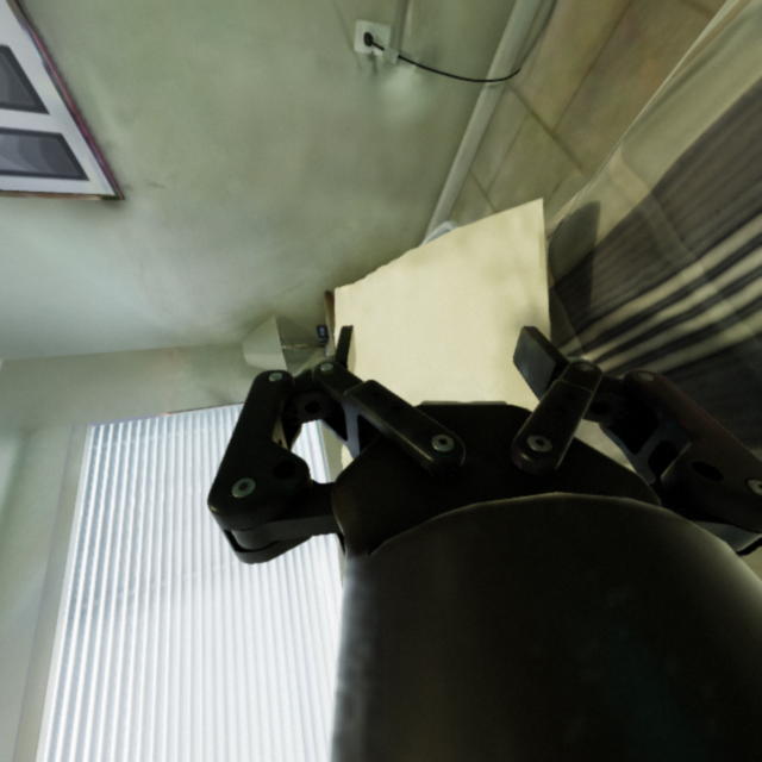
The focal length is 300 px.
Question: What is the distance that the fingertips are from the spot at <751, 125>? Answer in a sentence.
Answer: That's about 0.175 m.

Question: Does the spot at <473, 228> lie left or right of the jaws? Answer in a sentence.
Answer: That's right.

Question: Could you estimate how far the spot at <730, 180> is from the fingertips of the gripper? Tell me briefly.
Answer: 0.164 m in a straight line.

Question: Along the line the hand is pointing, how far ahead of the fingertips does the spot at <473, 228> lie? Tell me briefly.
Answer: About 0.117 m along the axis.

